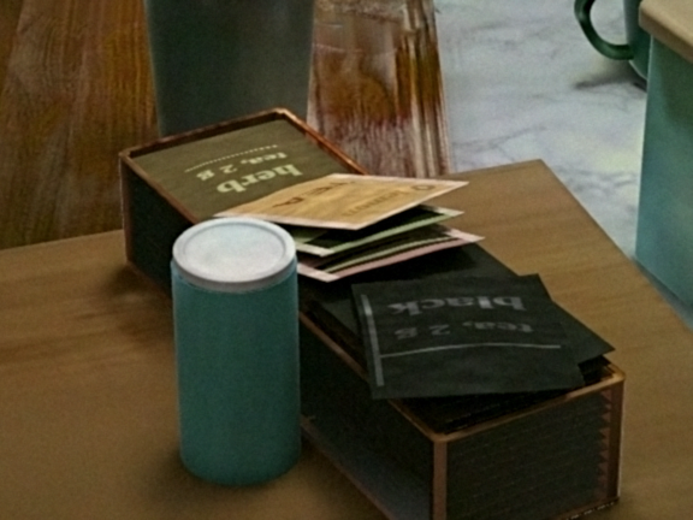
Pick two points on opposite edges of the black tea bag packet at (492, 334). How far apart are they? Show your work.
True size ≈ 6.9 cm
Endpoints: (363, 341), (565, 331)
Apparent size = √((565 - 363)² + (341 - 331)²) = 202 px
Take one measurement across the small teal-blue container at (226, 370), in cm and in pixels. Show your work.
True size ≈ 4.4 cm
Endpoints: (176, 372), (299, 369)
Apparent size = √((299 - 176)² + (372 - 369)²) = 123 px
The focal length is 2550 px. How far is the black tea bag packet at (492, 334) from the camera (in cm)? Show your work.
Distance from the camera = focal length · true size / apparent size = 2550 · 6.9 / 202 = 87.1 cm
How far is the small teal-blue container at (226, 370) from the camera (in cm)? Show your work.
Distance from the camera = focal length · true size / apparent size = 2550 · 4.4 / 123 = 91.2 cm
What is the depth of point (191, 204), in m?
1.000
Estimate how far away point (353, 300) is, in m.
0.907
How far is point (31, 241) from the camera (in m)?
1.304
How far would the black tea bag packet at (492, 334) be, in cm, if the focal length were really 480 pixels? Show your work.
Distance from the camera = focal length · true size / apparent size = 480 · 6.9 / 202 = 16.4 cm
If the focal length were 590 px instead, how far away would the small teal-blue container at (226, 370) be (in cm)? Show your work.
Distance from the camera = focal length · true size / apparent size = 590 · 4.4 / 123 = 21.1 cm
